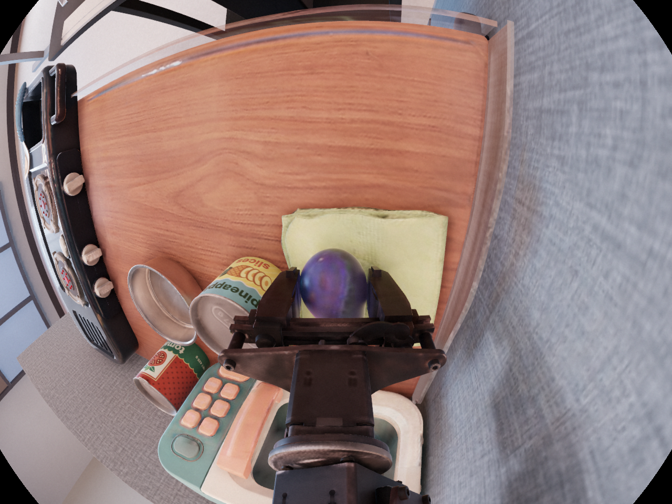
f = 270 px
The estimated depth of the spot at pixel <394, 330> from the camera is 11.0 cm.
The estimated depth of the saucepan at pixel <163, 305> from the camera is 26.2 cm.
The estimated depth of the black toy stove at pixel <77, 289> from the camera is 23.8 cm.
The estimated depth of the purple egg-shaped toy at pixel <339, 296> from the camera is 14.3 cm.
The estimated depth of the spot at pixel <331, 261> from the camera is 14.6 cm.
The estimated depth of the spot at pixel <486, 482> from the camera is 8.0 cm.
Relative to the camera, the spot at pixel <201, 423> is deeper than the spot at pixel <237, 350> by 8.6 cm.
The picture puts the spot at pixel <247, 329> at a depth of 12.0 cm.
